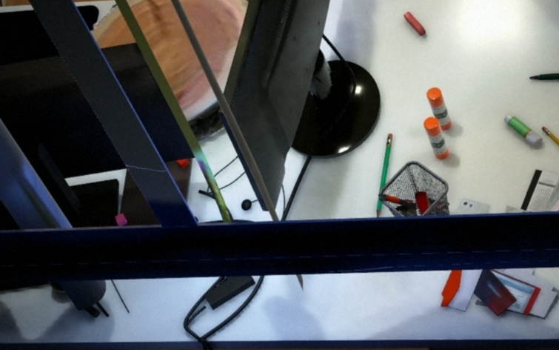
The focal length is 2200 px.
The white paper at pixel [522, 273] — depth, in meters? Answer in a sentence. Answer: The z-distance from the camera to the white paper at pixel [522, 273] is 3.77 m.
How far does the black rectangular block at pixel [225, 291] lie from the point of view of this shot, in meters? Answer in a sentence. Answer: The depth at the black rectangular block at pixel [225, 291] is 3.89 m.
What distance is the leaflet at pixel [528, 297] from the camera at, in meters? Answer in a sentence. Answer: The distance between the camera and the leaflet at pixel [528, 297] comes out to 3.74 m.
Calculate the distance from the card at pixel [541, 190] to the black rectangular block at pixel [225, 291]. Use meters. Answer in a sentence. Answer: The card at pixel [541, 190] and the black rectangular block at pixel [225, 291] are 0.58 m apart.
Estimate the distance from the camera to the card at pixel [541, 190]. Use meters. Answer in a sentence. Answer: The image puts the card at pixel [541, 190] at a depth of 3.85 m.
